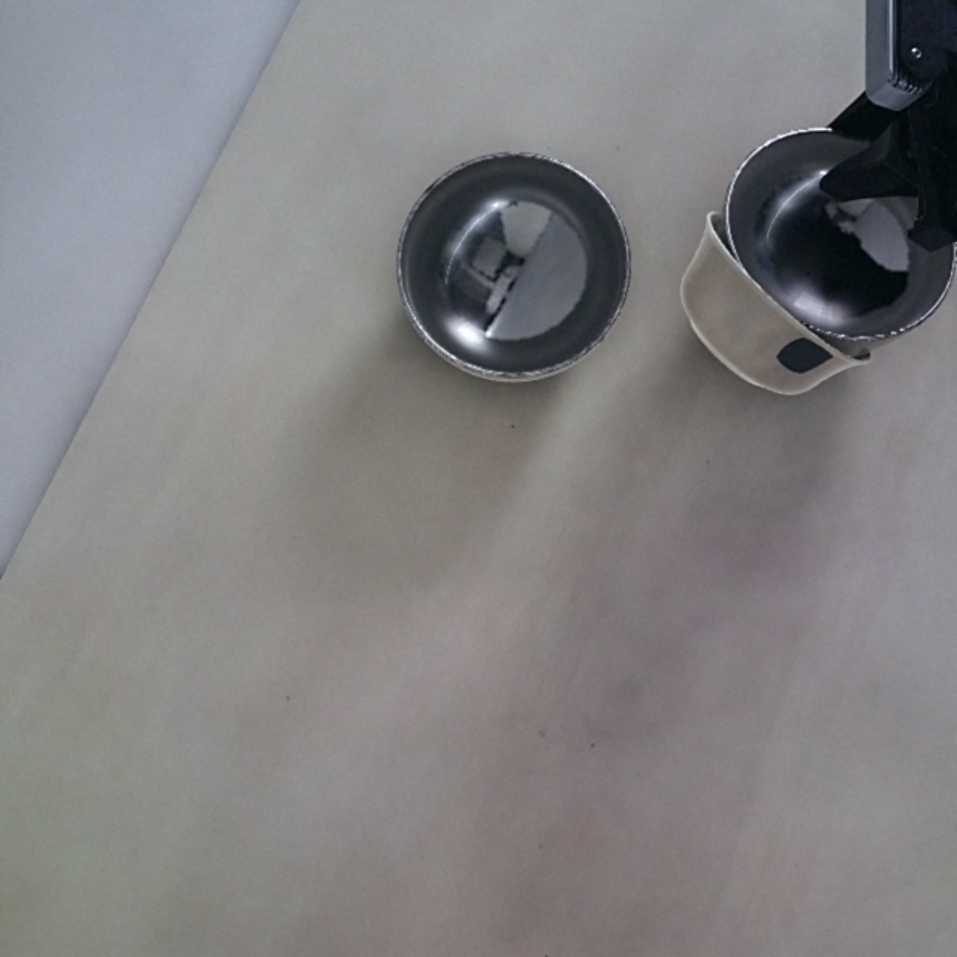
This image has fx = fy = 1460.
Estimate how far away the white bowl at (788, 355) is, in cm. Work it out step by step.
Physical size ≈ 10.1 cm
Edge pixels: (692, 261), (820, 381)
Size in the image = √((820 − 692)² + (381 − 261)²) = 175 px
Depth = focal length × physical size / size in the image = 1460 × 10.1 / 175 = 84.3 cm
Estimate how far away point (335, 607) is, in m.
0.89
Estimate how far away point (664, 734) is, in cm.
87.3
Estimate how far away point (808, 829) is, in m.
0.86
